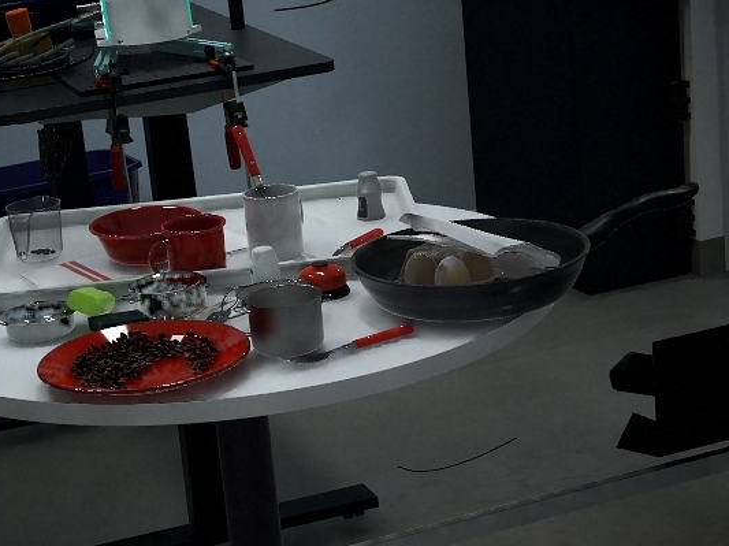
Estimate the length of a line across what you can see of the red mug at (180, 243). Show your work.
Real size: about 9.7 cm
Opposite edges: (153, 245), (224, 241)
Apparent size = sqrt((224 - 153)^2 + (245 - 241)^2) = 71 px
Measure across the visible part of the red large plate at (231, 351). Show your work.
Real size: about 25.8 cm
Opposite edges: (37, 370), (250, 346)
Apparent size = sqrt((250 - 37)^2 + (370 - 346)^2) = 214 px
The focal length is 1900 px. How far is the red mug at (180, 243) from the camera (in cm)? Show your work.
Depth = focal length * real size / apparent size = 1900 * 9.7 / 71 = 259.6 cm
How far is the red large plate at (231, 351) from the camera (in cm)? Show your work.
Depth = focal length * real size / apparent size = 1900 * 25.8 / 214 = 229.1 cm
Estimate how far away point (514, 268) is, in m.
2.462
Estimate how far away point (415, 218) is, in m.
2.392
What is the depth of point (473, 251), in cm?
237.2
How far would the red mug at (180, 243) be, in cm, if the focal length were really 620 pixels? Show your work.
Depth = focal length * real size / apparent size = 620 * 9.7 / 71 = 84.7 cm
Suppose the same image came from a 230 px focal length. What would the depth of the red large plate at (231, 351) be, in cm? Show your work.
Depth = focal length * real size / apparent size = 230 * 25.8 / 214 = 27.7 cm
